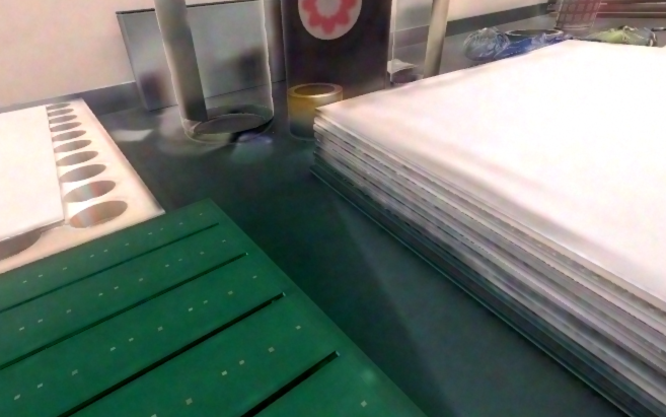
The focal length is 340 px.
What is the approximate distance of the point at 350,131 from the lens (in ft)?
0.69

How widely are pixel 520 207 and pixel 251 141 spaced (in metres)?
0.25

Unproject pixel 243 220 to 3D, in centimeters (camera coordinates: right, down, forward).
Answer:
(-6.0, 0.7, 21.8)

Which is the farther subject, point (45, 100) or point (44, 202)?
point (45, 100)

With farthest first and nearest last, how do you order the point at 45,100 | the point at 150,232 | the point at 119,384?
the point at 45,100, the point at 150,232, the point at 119,384

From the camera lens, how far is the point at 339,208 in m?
0.23

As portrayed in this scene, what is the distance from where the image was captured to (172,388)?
7.3cm

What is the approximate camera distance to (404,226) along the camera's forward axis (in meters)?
0.20

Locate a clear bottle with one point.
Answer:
(425, 5)

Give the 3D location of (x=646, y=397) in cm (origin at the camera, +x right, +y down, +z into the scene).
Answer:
(9.4, 5.7, 12.4)

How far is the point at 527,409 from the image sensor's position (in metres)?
0.13

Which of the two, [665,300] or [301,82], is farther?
[301,82]

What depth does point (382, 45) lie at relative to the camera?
36.3 cm

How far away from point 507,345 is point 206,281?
0.12 meters

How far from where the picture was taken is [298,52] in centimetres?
35.3

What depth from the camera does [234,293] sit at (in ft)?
0.32

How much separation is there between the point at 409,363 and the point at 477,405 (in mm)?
24

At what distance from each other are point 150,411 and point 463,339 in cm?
12.2
